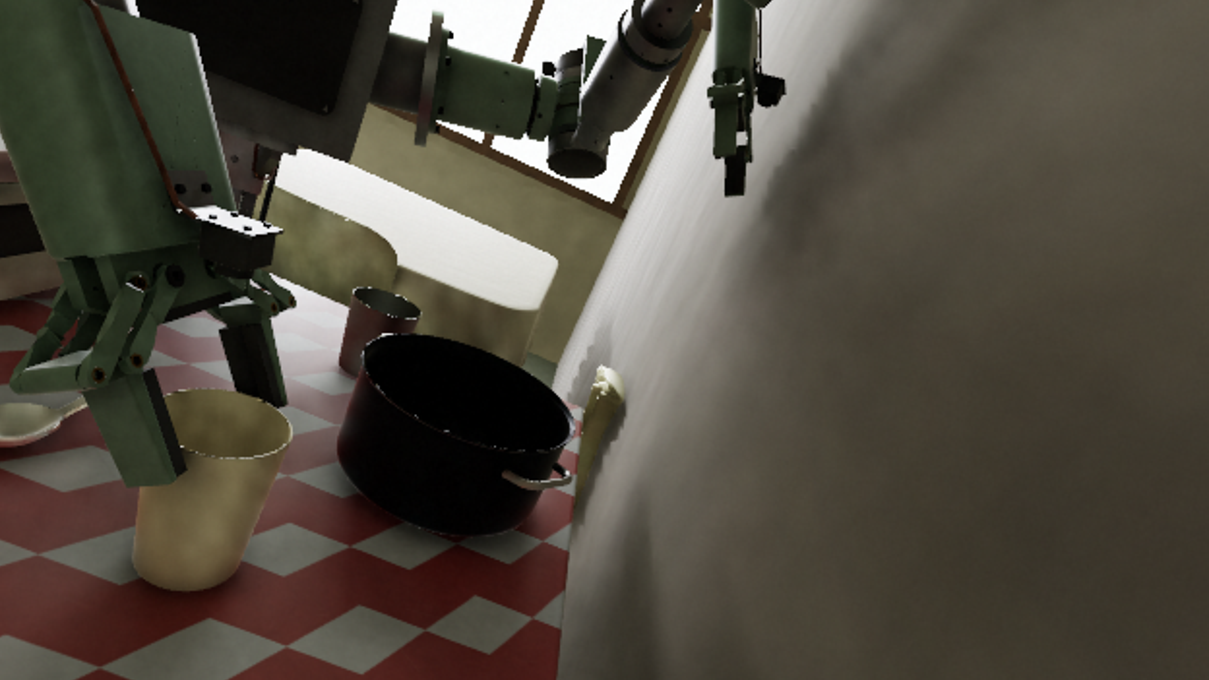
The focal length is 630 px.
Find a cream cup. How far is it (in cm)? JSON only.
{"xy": [214, 434], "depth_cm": 35.2}
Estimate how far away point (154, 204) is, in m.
0.268
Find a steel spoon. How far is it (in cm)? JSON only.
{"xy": [10, 419], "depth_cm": 37.3}
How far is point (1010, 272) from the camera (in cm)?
27.9
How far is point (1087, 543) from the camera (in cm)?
19.5
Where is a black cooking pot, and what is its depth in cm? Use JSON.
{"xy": [477, 473], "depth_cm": 43.4}
